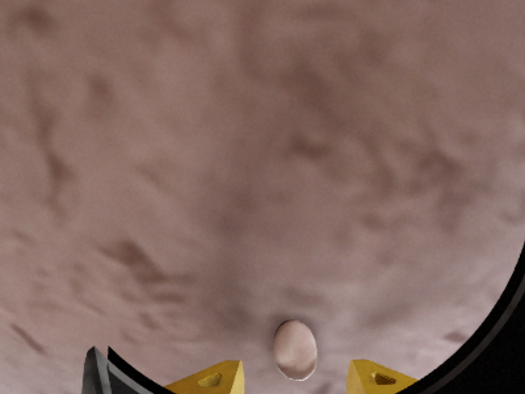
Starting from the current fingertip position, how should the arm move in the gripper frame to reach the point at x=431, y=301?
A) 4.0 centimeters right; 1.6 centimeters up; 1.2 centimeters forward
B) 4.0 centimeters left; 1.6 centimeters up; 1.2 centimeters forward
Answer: A
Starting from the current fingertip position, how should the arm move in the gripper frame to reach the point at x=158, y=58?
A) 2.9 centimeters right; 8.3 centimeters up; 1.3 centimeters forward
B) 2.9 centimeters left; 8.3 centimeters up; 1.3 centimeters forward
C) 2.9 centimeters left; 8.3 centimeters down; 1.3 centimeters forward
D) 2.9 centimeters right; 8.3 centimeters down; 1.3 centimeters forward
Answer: B
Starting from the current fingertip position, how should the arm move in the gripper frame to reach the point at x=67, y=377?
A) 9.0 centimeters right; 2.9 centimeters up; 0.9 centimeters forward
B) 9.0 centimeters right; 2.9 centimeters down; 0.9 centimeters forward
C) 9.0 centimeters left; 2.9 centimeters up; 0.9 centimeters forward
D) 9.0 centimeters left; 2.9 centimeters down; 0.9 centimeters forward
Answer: D
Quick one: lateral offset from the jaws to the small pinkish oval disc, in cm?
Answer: 0.2 centimeters right.
